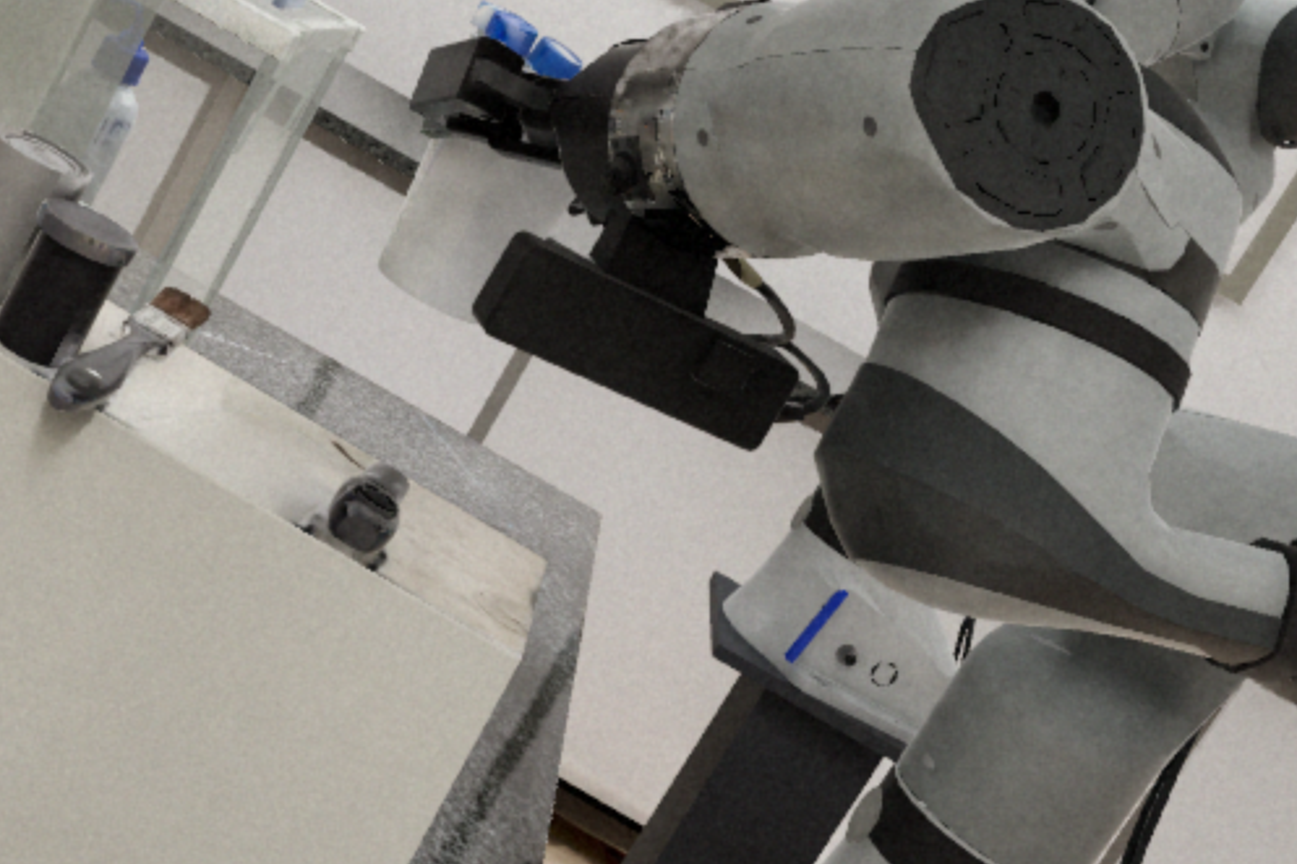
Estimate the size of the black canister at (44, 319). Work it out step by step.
Real span ≈ 4.4 cm
Endpoints: (24, 359), (79, 253)
Apparent span = √((79 − 24)² + (359 − 253)²) = 119 px
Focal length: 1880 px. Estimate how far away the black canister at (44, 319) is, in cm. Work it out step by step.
Distance from the camera = focal length × real span / apparent span = 1880 × 4.4 / 119 = 69.5 cm
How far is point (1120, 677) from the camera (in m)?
0.974
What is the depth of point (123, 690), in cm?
67.8
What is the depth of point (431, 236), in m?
0.820
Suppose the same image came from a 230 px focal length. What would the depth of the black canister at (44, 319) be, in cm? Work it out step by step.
Distance from the camera = focal length × real span / apparent span = 230 × 4.4 / 119 = 8.5 cm
